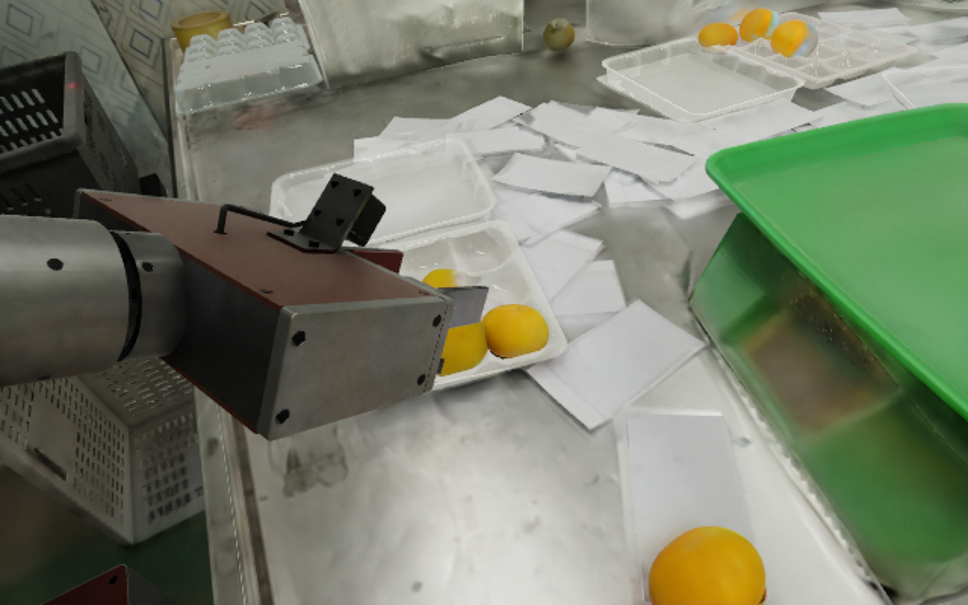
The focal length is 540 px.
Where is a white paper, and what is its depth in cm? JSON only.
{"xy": [610, 117], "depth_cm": 66.6}
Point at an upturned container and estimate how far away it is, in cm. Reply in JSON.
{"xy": [229, 74], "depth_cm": 77.8}
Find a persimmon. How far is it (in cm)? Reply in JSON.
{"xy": [527, 325], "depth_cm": 37.6}
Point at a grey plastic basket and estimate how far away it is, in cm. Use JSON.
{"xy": [124, 493], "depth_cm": 122.6}
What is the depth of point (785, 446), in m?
0.34
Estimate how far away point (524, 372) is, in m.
0.40
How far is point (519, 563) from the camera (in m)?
0.30
